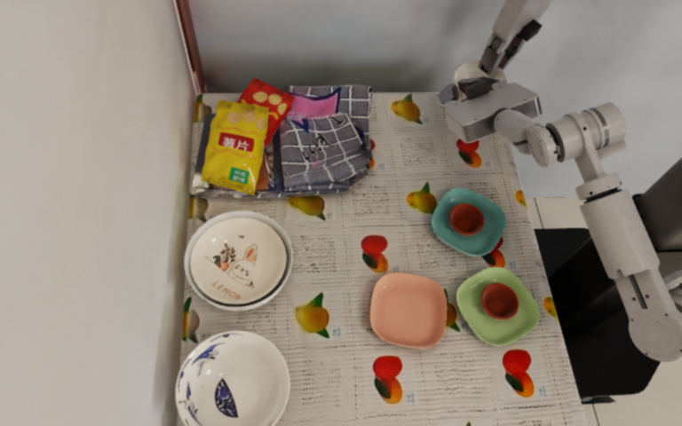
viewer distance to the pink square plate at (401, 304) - 106 cm
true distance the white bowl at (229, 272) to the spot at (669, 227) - 88 cm
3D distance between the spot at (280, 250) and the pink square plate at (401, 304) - 26 cm
